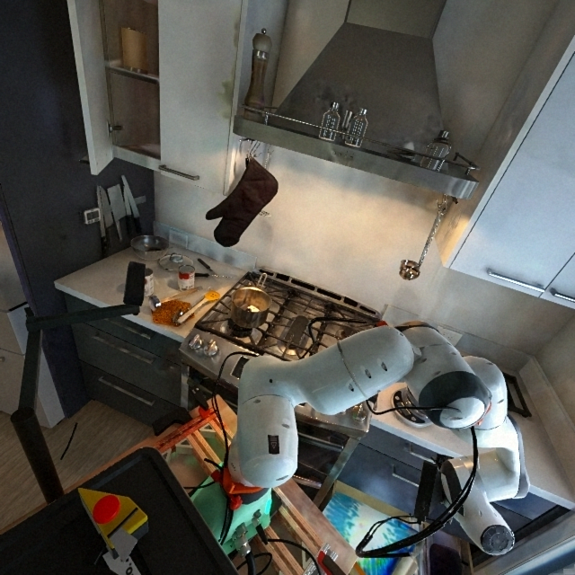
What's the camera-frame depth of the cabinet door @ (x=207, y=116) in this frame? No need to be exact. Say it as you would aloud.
One hundred ten centimetres.
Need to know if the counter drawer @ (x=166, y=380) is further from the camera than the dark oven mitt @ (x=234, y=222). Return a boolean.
True
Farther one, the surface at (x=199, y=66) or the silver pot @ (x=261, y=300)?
The silver pot @ (x=261, y=300).
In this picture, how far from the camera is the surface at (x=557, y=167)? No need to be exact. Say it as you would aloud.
Eighty-five centimetres.
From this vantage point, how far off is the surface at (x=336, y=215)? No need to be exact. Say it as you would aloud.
One hundred forty-four centimetres.
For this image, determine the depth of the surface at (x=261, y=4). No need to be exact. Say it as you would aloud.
Ninety-seven centimetres.
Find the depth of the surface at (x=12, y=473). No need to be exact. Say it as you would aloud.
One hundred forty-five centimetres.
